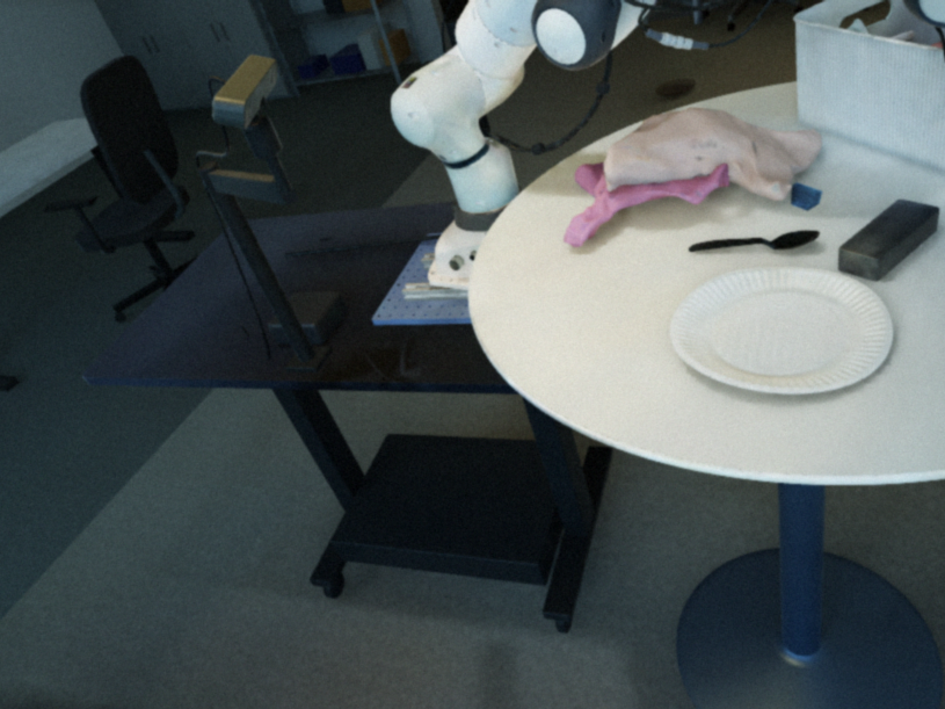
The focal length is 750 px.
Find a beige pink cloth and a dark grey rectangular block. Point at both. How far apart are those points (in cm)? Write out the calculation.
Beige pink cloth: pixel (674, 156), depth ≈ 105.8 cm
Dark grey rectangular block: pixel (896, 233), depth ≈ 85.4 cm
Offset across the image ≈ 25.3 cm
Depth offset = 105.8 - 85.4 = 20.4 cm
Total distance = sqrt(offset across the image^2 + depth offset^2) = sqrt(25.3^2 + 20.4^2) = 32.5 cm
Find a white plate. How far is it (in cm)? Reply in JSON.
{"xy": [761, 305], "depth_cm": 86.5}
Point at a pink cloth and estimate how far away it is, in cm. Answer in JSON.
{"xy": [607, 205], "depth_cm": 105.6}
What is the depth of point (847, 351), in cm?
77.4
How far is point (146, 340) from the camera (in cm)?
163.5
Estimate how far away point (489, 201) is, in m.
1.260
